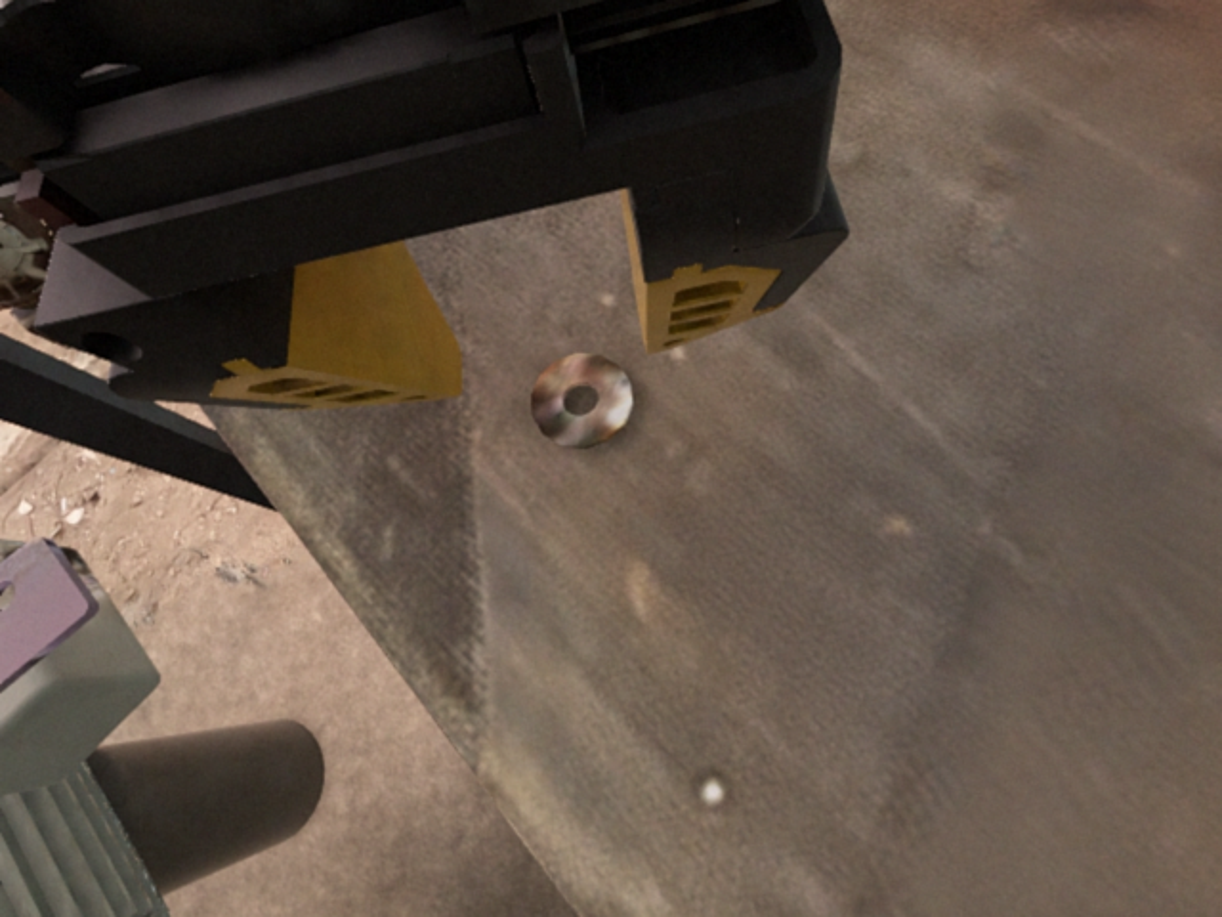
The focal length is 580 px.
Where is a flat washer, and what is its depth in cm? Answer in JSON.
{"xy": [564, 377], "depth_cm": 17.3}
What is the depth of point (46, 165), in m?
0.047
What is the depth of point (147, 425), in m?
0.483
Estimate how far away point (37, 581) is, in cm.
41.0
